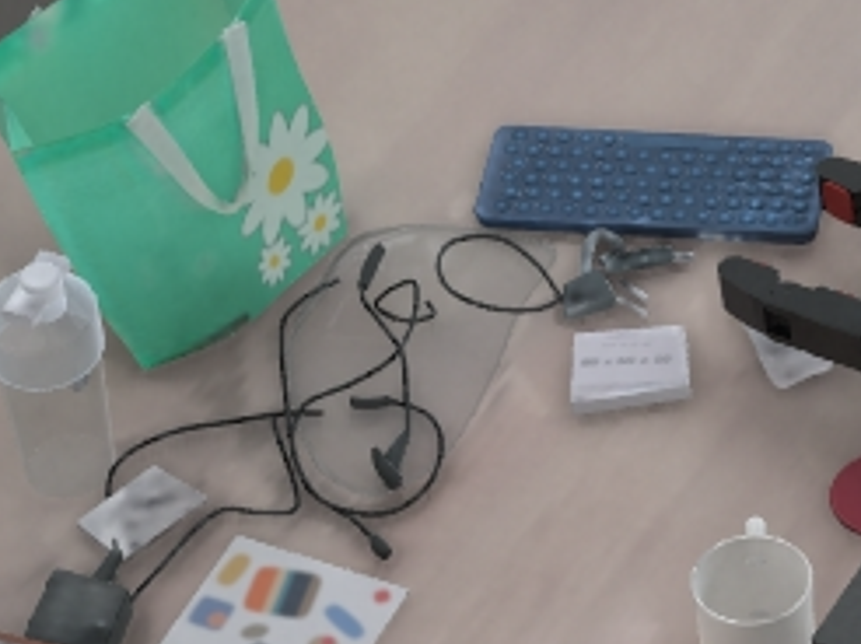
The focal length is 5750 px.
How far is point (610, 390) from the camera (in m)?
4.381
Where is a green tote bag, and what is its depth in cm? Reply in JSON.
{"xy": [145, 57], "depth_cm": 448.2}
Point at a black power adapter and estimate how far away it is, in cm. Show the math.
Position in the image: (68, 610)
Edge pixels: (45, 586), (132, 607)
Apparent size = √((132 − 45)² + (607 − 586)²) = 89 px
Actual size ≈ 6.8 cm
Distance = focal length × actual size / apparent size = 5750 × 6.8 / 89 = 439.3 cm
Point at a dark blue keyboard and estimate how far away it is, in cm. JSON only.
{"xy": [551, 197], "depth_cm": 453.8}
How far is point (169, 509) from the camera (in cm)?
433.9
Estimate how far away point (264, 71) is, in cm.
440.4
